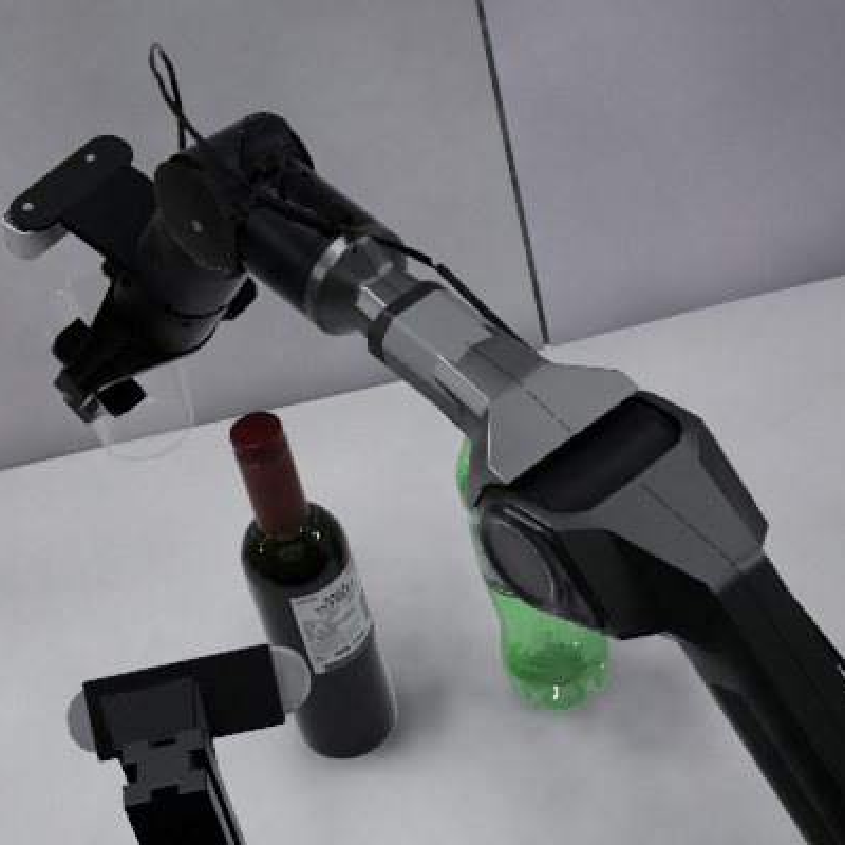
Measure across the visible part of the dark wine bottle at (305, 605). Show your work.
Actual size ≈ 6.0 cm
Opposite edges: (260, 620), (360, 587)
Size in the image = sqrt((360 - 260)^2 + (620 - 587)^2) = 105 px
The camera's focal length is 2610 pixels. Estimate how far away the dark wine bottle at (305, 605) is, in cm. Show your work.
Distance from the camera = focal length * actual size / size in the image = 2610 * 6.0 / 105 = 149.1 cm
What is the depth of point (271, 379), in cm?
176.2
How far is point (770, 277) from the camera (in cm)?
173.5
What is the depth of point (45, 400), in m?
1.76
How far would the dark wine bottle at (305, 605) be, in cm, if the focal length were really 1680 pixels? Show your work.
Distance from the camera = focal length * actual size / size in the image = 1680 * 6.0 / 105 = 96.0 cm
